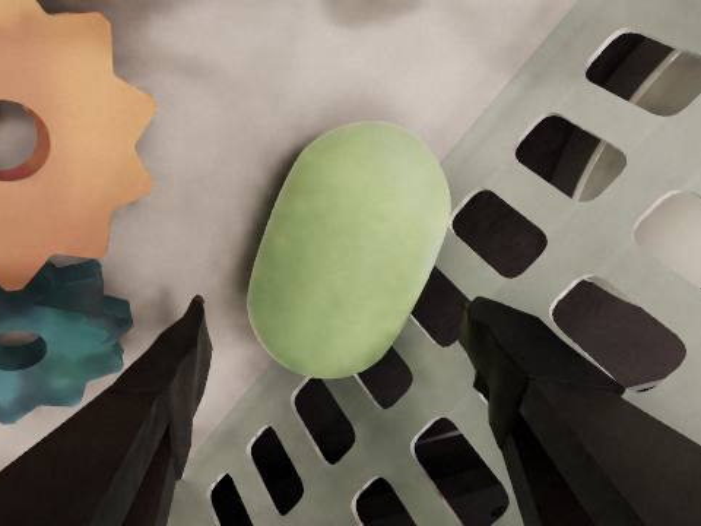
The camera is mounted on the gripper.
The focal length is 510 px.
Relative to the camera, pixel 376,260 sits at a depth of 10.6 centimeters.
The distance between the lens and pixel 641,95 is 16.6 centimeters.
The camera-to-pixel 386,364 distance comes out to 22.2 centimeters.
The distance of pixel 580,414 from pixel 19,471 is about 7.7 centimeters.
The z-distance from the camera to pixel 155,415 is 7.7 centimeters.
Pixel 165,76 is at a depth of 10.3 centimeters.
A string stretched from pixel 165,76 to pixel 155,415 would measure 6.8 centimeters.
